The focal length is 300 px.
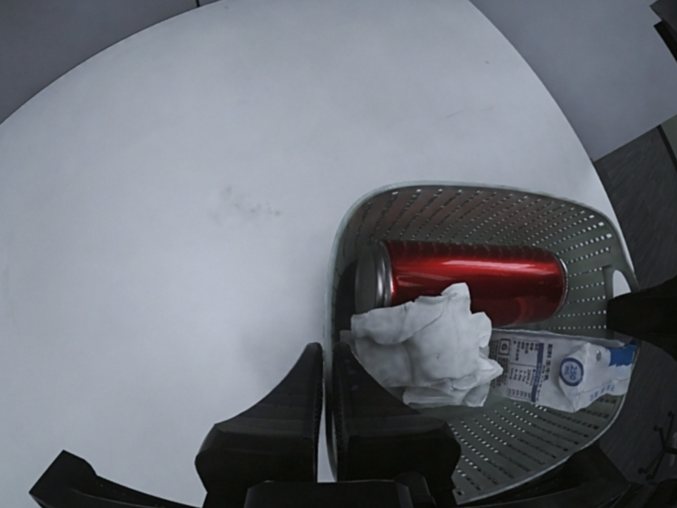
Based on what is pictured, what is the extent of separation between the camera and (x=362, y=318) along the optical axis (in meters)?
0.145

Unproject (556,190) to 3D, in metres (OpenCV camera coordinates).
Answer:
(0.256, -0.072, 0.287)

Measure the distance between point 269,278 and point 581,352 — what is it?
0.677 ft

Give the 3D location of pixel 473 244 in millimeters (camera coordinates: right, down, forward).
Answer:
(85, -5, 178)

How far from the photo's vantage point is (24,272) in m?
0.180

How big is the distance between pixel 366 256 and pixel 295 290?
0.216 feet

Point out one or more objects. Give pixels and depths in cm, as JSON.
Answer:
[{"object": "white tissue", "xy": [414, 353], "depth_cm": 14.9}]

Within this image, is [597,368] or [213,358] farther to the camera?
[213,358]

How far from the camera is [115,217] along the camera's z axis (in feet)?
0.680

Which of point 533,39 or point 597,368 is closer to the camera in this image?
point 597,368

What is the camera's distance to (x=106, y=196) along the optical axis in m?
0.208

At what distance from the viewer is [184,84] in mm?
237

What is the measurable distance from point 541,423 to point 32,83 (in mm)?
620

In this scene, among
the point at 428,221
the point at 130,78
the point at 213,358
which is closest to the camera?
the point at 428,221

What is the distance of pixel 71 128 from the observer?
0.688ft

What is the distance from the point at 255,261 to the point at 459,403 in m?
0.176

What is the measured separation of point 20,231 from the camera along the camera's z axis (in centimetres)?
18.4

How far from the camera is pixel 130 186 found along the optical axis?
214 millimetres
